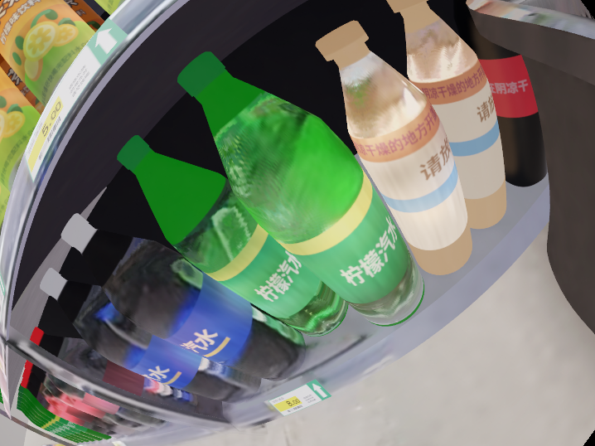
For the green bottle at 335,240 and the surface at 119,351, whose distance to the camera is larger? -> The surface at 119,351.
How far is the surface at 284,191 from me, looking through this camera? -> 153 millimetres.
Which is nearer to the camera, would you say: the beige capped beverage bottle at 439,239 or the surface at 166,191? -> The surface at 166,191.
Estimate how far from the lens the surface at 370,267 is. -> 202 millimetres.
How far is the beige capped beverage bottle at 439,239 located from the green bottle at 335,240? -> 134 millimetres.
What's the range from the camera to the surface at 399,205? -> 220 millimetres.
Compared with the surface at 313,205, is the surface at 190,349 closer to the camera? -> No.
